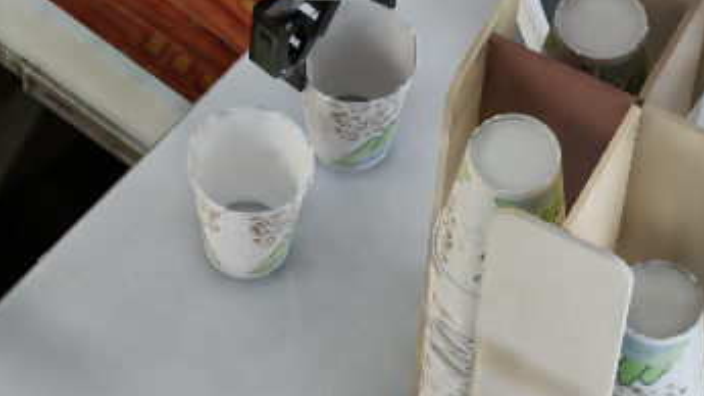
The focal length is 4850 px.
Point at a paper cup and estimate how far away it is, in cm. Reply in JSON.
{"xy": [245, 176], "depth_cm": 345.8}
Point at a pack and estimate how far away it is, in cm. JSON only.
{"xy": [109, 17], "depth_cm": 372.1}
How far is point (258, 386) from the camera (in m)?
3.415
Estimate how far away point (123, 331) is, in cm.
343.5
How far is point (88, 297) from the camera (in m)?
3.448
